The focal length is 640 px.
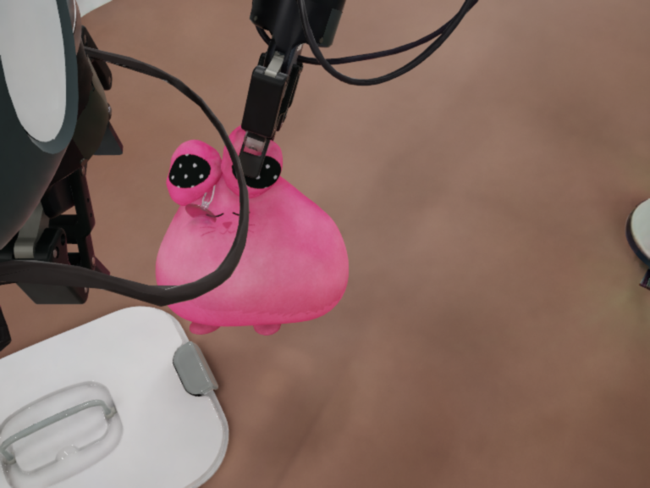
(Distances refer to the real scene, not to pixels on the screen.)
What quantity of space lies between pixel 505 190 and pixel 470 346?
27.1 centimetres

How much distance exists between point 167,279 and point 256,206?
4.48 inches

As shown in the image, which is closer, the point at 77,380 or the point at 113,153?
the point at 113,153

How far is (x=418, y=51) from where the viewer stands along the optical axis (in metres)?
1.135

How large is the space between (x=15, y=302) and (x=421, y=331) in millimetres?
510

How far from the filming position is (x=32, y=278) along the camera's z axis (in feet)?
0.663

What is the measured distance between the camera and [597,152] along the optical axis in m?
1.010

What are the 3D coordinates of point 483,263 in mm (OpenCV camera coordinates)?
(215, 27, 875)

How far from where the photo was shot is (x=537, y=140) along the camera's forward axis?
1.020m

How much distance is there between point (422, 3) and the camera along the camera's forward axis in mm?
1219

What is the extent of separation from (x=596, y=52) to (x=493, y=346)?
65.2 centimetres

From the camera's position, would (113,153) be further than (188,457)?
No

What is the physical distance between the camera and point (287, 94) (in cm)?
55.7

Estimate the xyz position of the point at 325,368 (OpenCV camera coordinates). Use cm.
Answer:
(0.1, 15.0, 77.4)

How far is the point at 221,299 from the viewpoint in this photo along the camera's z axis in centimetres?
58.9

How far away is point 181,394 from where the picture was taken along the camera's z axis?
732mm

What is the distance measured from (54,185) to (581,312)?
708 mm

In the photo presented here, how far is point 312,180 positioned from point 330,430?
0.376 m

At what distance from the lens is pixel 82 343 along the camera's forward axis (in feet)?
2.509

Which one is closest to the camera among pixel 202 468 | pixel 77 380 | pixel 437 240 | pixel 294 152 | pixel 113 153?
pixel 113 153

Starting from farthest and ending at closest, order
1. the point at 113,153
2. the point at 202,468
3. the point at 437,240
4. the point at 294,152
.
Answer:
the point at 294,152 → the point at 437,240 → the point at 202,468 → the point at 113,153

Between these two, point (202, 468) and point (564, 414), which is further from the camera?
point (564, 414)

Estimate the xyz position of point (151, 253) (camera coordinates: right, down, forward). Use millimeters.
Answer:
(-231, 13, 859)
